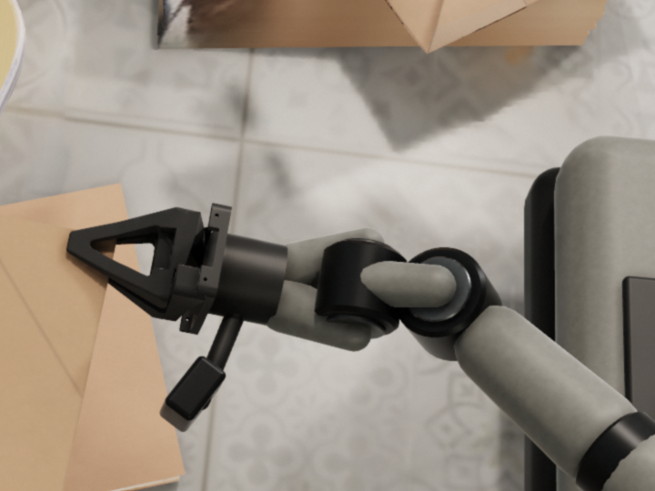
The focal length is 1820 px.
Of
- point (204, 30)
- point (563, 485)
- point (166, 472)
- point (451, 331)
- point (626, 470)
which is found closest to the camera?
point (626, 470)

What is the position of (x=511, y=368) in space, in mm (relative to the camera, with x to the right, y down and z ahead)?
(118, 79, 1170)

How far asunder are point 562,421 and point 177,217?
291mm

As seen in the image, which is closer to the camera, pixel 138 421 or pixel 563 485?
pixel 563 485

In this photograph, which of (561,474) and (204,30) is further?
(204,30)

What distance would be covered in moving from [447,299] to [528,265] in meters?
0.320

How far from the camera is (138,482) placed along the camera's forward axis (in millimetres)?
1451

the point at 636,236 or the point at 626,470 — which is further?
the point at 636,236

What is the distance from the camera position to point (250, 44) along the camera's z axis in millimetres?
1658

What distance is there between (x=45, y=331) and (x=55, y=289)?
1.19 inches

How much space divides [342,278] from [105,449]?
1.144 feet

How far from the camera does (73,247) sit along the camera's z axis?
1.222 m

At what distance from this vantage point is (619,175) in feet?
4.626

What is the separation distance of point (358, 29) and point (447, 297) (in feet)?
1.719

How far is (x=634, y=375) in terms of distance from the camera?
4.371 feet

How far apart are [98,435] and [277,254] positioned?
12.40 inches

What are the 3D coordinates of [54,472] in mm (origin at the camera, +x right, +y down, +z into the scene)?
(-177, 147, 1175)

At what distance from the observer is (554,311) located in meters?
1.452

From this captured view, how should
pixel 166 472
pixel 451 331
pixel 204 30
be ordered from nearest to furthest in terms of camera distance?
pixel 451 331
pixel 166 472
pixel 204 30

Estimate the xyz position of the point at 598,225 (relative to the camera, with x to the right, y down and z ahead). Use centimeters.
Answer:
(20.7, -1.6, 139.5)

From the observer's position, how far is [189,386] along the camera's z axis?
119.2 cm

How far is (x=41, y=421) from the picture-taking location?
118.5 cm

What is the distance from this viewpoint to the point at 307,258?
4.042 feet
